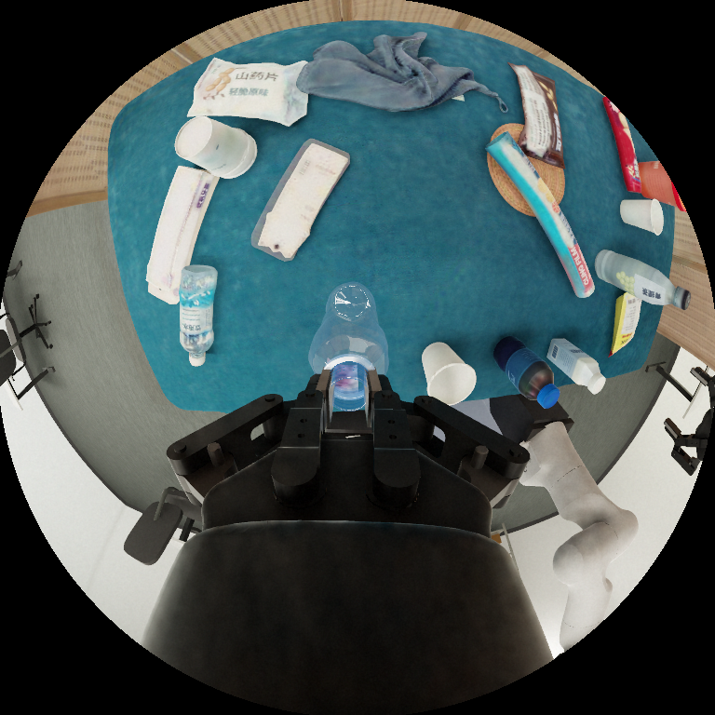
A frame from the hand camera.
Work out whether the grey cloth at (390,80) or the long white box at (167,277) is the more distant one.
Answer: long white box
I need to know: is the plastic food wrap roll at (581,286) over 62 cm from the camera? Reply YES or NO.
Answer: NO
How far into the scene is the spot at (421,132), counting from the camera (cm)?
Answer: 22.9
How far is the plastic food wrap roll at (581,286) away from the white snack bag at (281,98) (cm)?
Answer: 53.3
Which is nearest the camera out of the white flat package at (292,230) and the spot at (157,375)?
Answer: white flat package at (292,230)
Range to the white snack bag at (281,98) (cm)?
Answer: 18.0
